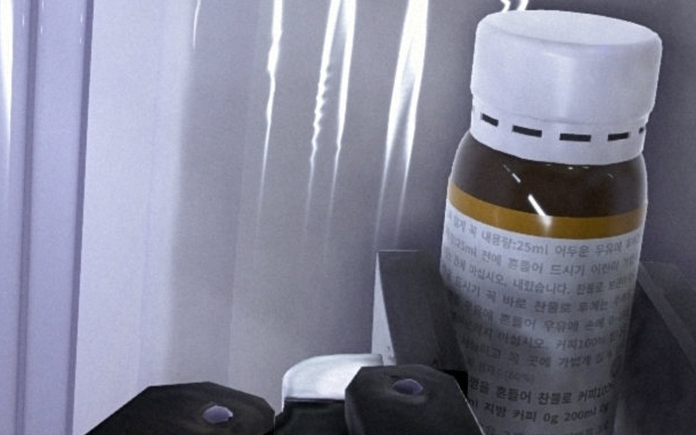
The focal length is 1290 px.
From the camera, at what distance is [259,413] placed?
0.393ft

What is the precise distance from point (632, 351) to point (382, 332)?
30 millimetres

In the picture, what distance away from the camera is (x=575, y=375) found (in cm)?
15.4

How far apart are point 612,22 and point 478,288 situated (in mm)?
36

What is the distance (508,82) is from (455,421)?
4.3 centimetres

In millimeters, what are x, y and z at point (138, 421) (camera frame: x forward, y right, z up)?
(117, -19, -19)

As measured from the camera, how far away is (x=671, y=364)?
14.7 cm

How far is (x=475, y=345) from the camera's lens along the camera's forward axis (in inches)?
6.12

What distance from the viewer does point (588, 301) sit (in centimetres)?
15.1

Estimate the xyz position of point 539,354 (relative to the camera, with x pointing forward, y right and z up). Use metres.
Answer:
(0.153, 0.022, -0.016)

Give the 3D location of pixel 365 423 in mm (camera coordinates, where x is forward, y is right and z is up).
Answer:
(118, 2, -19)

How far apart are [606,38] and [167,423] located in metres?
0.066

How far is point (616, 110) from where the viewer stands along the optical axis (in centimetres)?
14.5

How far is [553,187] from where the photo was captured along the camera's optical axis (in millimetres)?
146

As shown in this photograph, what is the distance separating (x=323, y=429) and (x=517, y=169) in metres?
0.039

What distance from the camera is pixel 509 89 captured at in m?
0.146

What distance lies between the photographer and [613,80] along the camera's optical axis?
14.3 cm
